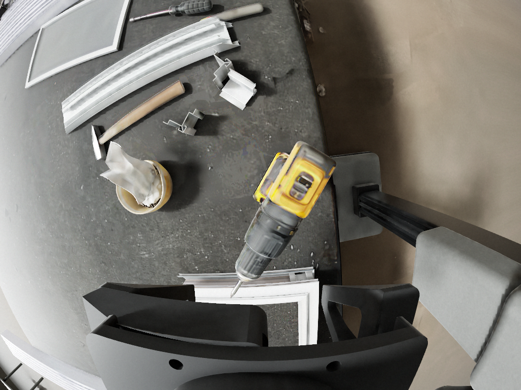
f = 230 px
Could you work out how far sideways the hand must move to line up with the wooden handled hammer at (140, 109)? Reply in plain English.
Lining my fingers up with the wooden handled hammer at (140, 109) takes a sideways move of 0.250 metres to the left.
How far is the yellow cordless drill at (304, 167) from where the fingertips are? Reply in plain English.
The Euclidean distance from the gripper fingertips to the yellow cordless drill at (304, 167) is 0.133 metres.
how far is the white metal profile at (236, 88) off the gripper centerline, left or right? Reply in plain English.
For the fingers to line up with the white metal profile at (236, 88), the hand should shift 0.045 metres to the left.
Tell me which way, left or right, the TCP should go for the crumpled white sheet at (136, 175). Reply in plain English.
Relative to my fingers, the crumpled white sheet at (136, 175) is on my left.
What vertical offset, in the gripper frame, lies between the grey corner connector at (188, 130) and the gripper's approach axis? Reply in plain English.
In the gripper's own frame, the grey corner connector at (188, 130)'s up/down displacement from the approach line is 0.182 metres up.
